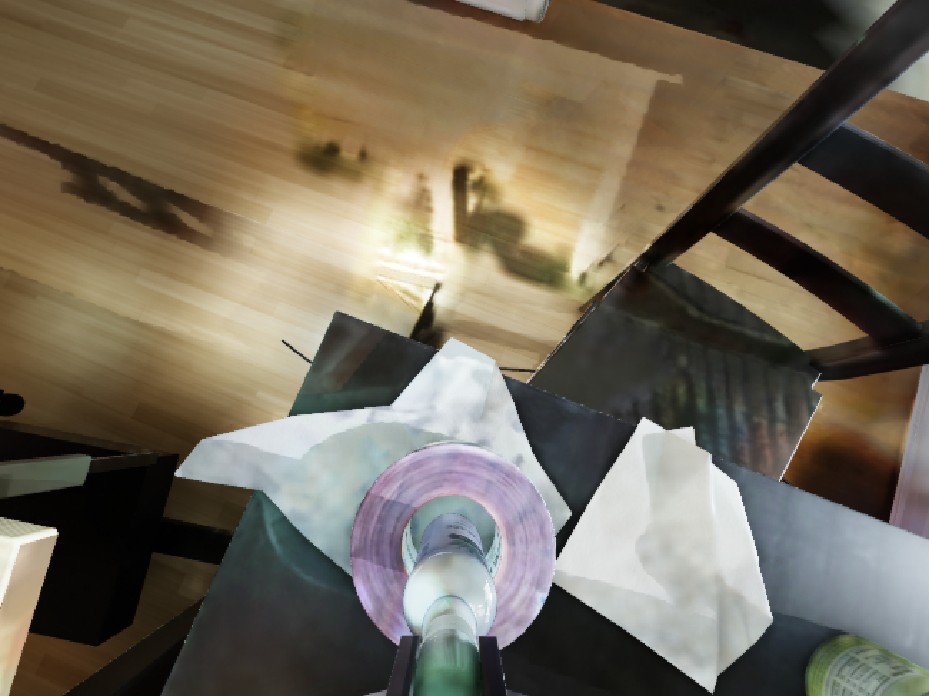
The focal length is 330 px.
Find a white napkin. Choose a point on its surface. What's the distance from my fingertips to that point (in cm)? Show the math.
Where the fingertips would meet: at (449, 660), depth ~ 13.1 cm
White napkin: at (646, 579), depth ~ 28.2 cm
Forward = object depth - fingertip depth = 28.2 - 13.1 = 15.1 cm
Right of the fingertips ~ 16.5 cm
Down from the fingertips ~ 5.7 cm
Straight-line distance = sqrt(forward**2 + right**2 + down**2) = sqrt(15.1**2 + 16.5**2 + 5.7**2) = 23.1 cm
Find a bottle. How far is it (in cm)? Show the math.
Pixel: (449, 590)
Edges: (408, 578), (494, 583)
Size in pixels = sqrt((494 - 408)**2 + (583 - 578)**2) = 86 px
True size ~ 4.5 cm
Distance = focal length * true size / size in pixels = 330 * 4.5 / 86 = 17.3 cm
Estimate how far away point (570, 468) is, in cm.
30.3
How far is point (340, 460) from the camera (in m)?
0.296
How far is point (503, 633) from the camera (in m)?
0.241
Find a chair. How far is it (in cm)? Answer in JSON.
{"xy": [625, 363], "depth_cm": 61.0}
